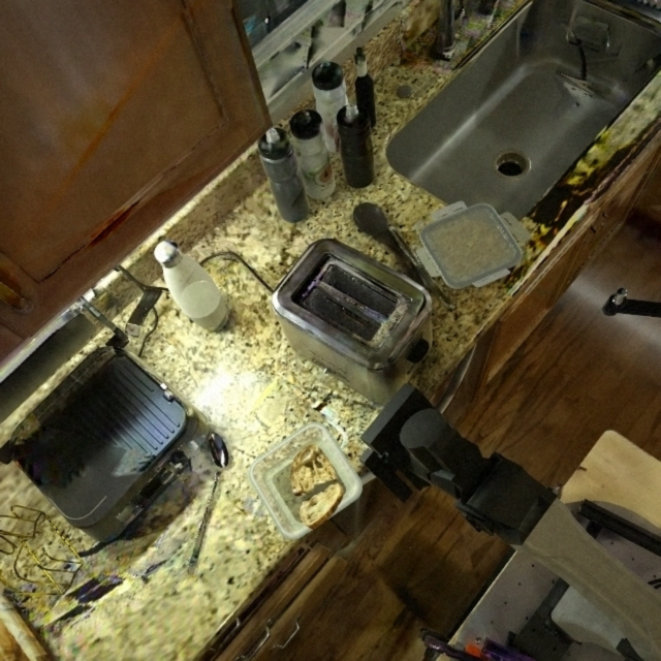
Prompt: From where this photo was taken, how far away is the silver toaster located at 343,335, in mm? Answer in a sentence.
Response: I'd estimate 1032 mm.

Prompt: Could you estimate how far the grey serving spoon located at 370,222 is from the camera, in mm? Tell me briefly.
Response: Maybe 1347 mm.

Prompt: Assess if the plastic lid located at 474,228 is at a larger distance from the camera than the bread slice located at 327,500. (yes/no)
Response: Yes

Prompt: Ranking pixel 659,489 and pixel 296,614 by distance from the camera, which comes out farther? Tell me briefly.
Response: Pixel 296,614, I'd say.

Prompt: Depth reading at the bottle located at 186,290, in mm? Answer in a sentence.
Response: It's roughly 1117 mm from the lens.

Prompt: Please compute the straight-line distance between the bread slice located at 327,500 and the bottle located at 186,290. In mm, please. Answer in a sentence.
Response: That's roughly 461 mm.

